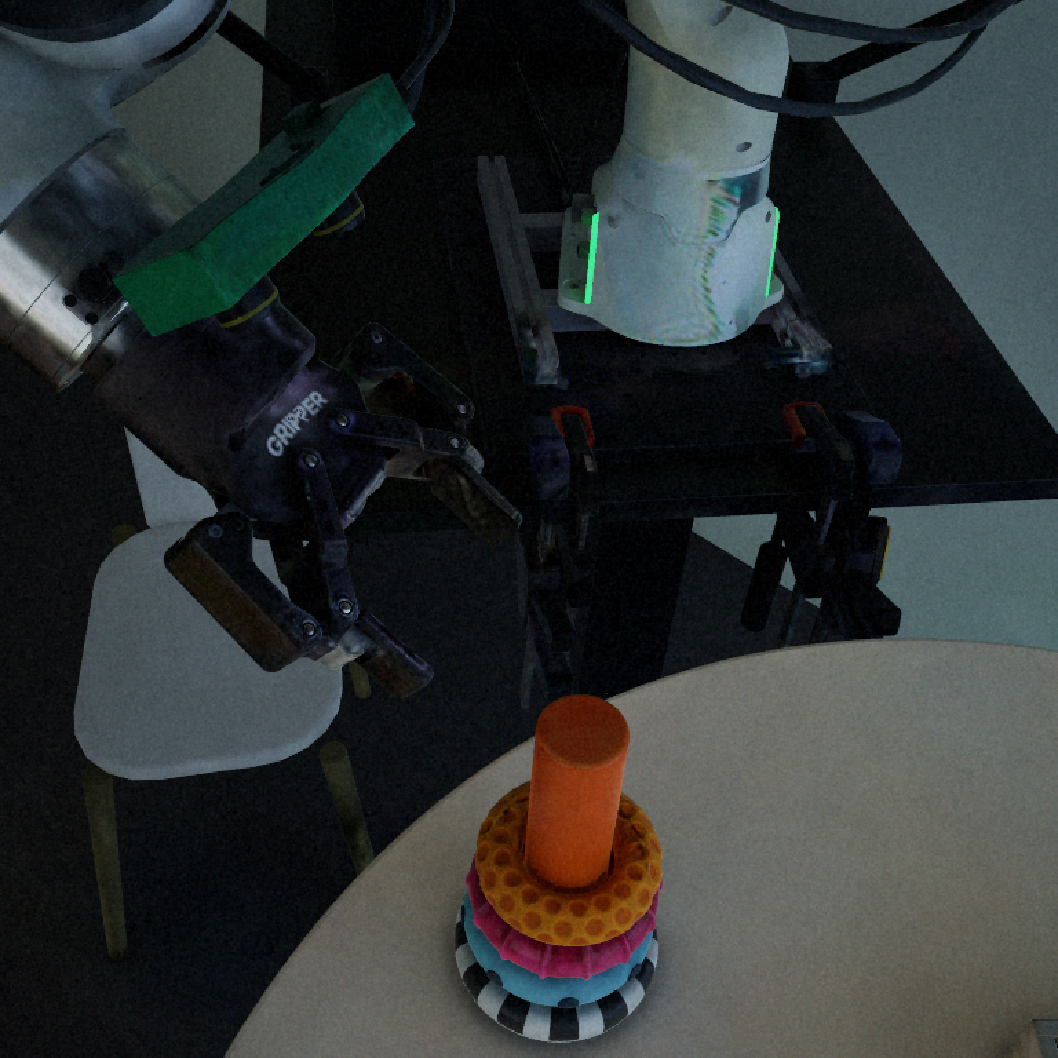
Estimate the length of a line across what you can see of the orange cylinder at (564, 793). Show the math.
Real span ≈ 3.9 cm
Edges: (530, 790), (619, 798)
Apparent span = √((619 - 530)² + (798 - 790)²) = 89 px
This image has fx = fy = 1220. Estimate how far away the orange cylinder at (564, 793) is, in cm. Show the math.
Distance = focal length × real span / apparent span = 1220 × 3.9 / 89 = 53.5 cm
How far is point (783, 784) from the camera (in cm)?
73.0
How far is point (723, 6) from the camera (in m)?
0.816
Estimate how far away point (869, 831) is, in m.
0.709
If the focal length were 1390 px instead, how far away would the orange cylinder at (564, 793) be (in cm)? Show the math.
Distance = focal length × real span / apparent span = 1390 × 3.9 / 89 = 60.9 cm
